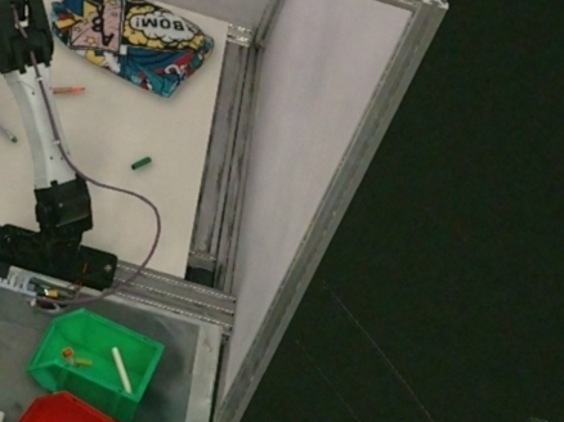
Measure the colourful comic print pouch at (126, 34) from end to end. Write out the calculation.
Physical size ≈ 29.7 cm
Endpoints: (60, 1), (196, 69)
Size in the image = √((196 - 60)² + (69 - 1)²) = 152 px
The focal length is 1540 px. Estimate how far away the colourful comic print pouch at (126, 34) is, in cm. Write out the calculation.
Depth = focal length × physical size / size in the image = 1540 × 29.7 / 152 = 300.9 cm
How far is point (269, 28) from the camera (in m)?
3.17
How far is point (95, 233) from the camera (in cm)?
265.8
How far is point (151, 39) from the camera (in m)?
3.00
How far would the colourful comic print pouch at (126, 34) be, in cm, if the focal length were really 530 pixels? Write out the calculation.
Depth = focal length × physical size / size in the image = 530 × 29.7 / 152 = 103.6 cm
